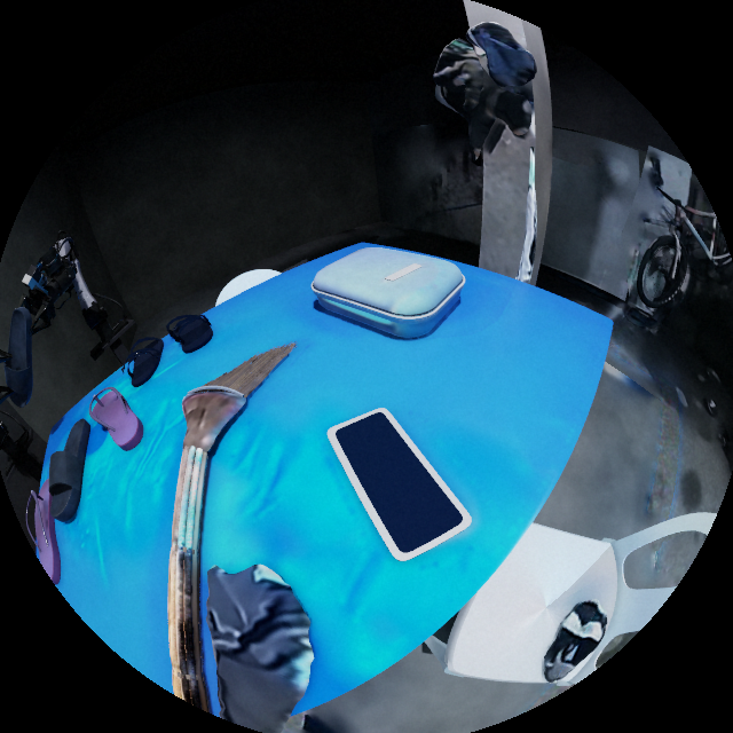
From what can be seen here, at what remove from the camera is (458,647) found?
0.914 feet

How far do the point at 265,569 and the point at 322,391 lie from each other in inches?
9.64

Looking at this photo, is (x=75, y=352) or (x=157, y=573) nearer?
(x=157, y=573)

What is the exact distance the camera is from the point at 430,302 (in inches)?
15.42

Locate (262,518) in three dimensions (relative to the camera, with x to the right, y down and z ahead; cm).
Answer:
(-11.3, 16.5, 23.7)

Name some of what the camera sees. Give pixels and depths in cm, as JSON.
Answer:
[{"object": "dark navy strap sandal", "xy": [144, 370], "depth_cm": 45.3}, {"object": "purple flip flop", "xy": [125, 420], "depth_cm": 33.2}, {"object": "dark gray slide sandal", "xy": [83, 428], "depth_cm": 31.4}, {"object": "hand broom", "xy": [199, 407], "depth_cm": 32.8}, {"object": "smartphone", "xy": [373, 460], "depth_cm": 26.8}, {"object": "pale blue hard case", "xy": [406, 302], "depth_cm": 38.8}]

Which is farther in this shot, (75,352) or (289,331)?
(75,352)

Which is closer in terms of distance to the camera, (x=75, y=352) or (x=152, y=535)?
(x=152, y=535)

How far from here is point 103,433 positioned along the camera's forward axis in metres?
0.34

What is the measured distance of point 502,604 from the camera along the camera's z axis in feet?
1.10

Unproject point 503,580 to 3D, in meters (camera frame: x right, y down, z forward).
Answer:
(0.293, 0.457, 0.374)

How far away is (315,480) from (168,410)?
0.31 metres

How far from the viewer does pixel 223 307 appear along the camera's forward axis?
24.73 inches

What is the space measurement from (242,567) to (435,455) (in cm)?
24.7

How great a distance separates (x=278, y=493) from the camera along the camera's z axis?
259 millimetres

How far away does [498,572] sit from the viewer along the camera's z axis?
390 millimetres

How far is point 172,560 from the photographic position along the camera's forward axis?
0.17m

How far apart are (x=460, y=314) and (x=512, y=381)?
0.601 feet
